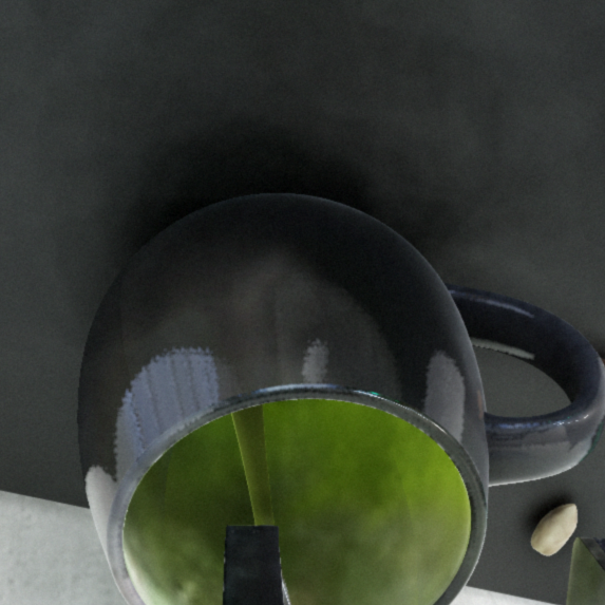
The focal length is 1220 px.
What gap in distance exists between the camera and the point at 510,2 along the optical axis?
1.094ft

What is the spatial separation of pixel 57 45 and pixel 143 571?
139 mm

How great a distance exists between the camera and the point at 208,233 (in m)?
0.301

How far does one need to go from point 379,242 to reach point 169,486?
9.9cm

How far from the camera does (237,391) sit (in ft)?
0.842

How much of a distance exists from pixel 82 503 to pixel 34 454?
0.025 m

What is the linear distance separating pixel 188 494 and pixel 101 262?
7.3 cm

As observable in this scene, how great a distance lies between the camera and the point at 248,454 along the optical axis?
1.031ft

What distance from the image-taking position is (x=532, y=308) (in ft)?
1.122

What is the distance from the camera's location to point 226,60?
13.06 inches

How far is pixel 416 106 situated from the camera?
1.131 ft

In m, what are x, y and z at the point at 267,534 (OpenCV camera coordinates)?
(-0.005, 0.030, 0.159)

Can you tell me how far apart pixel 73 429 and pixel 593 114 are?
0.183 metres

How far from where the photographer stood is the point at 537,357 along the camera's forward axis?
1.119ft

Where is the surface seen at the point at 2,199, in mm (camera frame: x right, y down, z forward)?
(-85, -29, 344)

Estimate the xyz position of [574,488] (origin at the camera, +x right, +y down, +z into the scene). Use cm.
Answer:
(9.3, 6.4, 42.1)

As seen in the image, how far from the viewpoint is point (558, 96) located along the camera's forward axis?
0.348 meters
